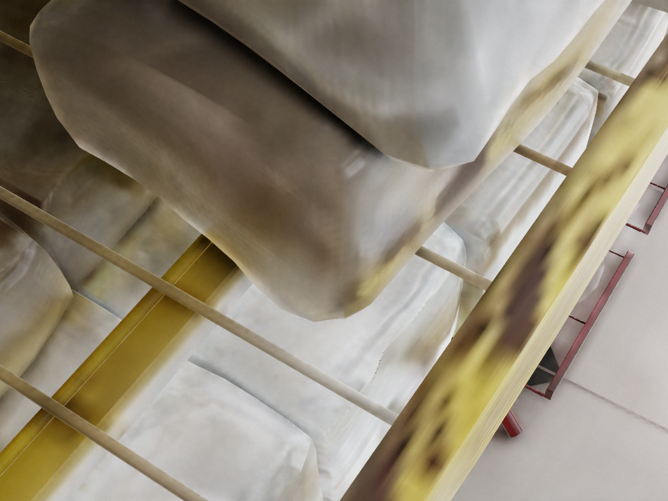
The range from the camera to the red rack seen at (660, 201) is 127.5 centimetres.
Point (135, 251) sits 42.6 centimetres from the camera.
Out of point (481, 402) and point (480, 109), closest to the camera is point (480, 109).
